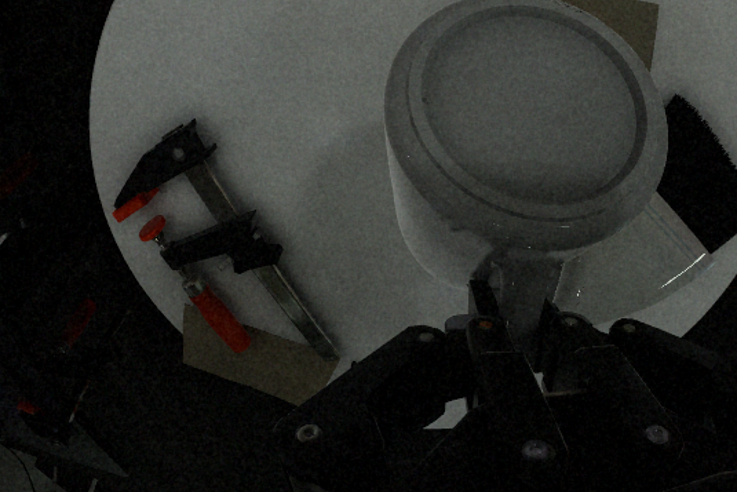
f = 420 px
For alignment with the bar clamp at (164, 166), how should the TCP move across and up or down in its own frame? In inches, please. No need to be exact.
left: 8 inches and up: 2 inches
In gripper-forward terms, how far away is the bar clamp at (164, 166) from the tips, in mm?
116 millimetres
